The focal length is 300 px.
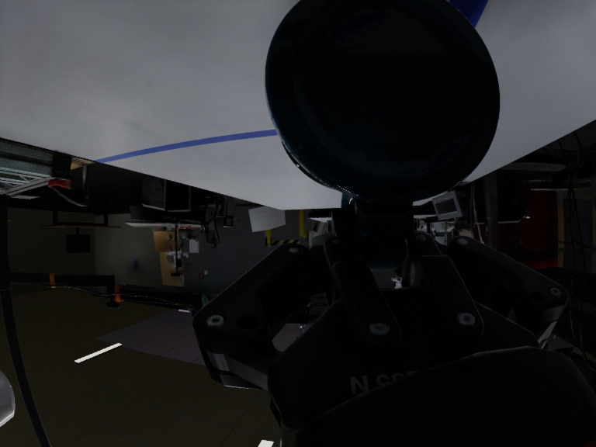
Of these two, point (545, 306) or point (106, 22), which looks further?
point (106, 22)

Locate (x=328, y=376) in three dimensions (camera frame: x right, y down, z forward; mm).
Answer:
(7, 37, 67)

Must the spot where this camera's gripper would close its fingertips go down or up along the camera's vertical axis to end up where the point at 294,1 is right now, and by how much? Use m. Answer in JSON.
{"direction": "up", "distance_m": 0.126}

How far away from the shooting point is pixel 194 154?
18.04 inches

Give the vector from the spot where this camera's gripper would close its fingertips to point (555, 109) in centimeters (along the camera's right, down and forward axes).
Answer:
(25.3, -13.0, 6.3)

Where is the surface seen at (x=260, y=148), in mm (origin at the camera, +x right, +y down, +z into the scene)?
(-58, -115, 450)

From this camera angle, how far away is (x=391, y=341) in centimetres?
6.9

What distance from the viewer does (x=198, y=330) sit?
8.1 centimetres

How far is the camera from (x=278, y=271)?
10.8 cm

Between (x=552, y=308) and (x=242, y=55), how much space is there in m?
0.23

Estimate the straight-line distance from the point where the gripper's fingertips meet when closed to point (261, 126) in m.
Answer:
0.23

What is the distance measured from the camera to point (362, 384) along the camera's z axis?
0.06 m

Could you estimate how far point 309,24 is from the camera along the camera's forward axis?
9.5 centimetres

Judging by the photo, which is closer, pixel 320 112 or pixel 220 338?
pixel 220 338

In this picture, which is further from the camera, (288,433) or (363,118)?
(363,118)

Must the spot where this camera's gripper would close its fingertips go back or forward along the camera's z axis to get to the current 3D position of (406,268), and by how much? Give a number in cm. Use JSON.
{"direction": "back", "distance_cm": 4.2}

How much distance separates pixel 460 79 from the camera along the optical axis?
98 mm

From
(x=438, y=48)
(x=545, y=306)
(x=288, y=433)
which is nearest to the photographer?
(x=288, y=433)

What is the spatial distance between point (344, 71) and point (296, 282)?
0.08 meters

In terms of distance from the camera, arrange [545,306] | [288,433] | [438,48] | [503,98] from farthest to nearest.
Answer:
[503,98], [438,48], [545,306], [288,433]

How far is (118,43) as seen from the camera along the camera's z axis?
15.5 centimetres

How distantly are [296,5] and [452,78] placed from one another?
6.6 cm

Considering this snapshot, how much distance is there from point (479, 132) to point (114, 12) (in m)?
0.20

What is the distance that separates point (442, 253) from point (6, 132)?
0.46m

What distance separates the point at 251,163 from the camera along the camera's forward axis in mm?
545

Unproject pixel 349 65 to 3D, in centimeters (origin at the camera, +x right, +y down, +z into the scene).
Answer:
(1.9, -5.8, 10.0)

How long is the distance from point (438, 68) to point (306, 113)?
56 mm
